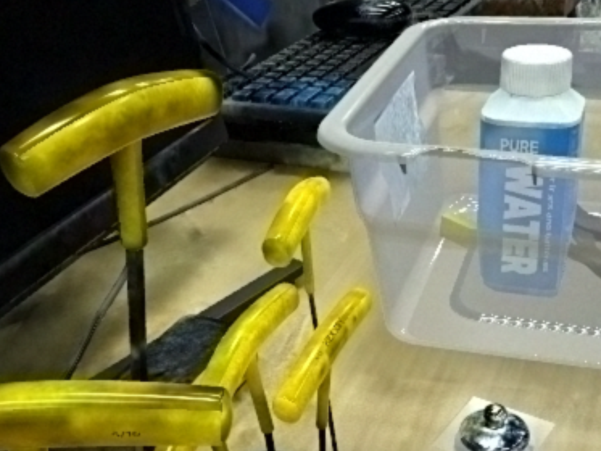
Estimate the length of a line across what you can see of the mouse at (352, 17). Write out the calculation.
Physical size: about 10.3 cm
Endpoints: (312, 17), (412, 17)
Apparent size = 412 - 312 = 100 px
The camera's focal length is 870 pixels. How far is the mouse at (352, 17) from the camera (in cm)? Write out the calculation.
Distance from the camera = focal length * physical size / apparent size = 870 * 10.3 / 100 = 89.6 cm
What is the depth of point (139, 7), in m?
0.55
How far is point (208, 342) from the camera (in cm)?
48.2
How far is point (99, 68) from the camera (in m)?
0.51
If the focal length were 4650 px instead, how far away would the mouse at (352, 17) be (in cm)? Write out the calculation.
Distance from the camera = focal length * physical size / apparent size = 4650 * 10.3 / 100 = 478.9 cm
